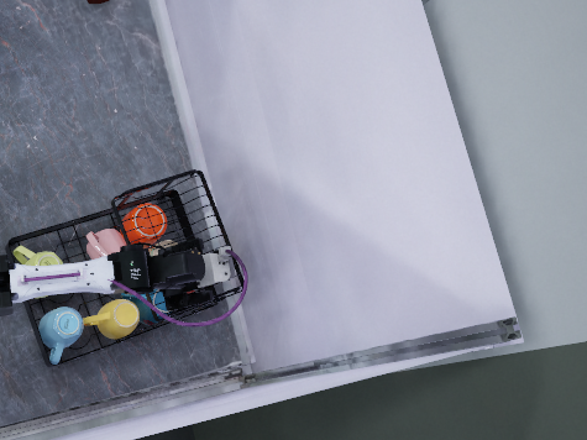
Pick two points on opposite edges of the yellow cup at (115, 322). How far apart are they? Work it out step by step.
Physical size ~ 7.8 cm
Endpoints: (104, 305), (123, 335)
Apparent size = sqrt((123 - 104)**2 + (335 - 305)**2) = 36 px
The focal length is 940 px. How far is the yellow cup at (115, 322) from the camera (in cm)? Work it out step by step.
Depth = focal length * physical size / apparent size = 940 * 7.8 / 36 = 203.7 cm
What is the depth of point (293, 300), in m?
1.941
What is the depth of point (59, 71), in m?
2.172
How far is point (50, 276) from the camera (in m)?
1.613
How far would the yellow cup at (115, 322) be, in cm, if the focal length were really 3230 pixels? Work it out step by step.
Depth = focal length * physical size / apparent size = 3230 * 7.8 / 36 = 699.8 cm
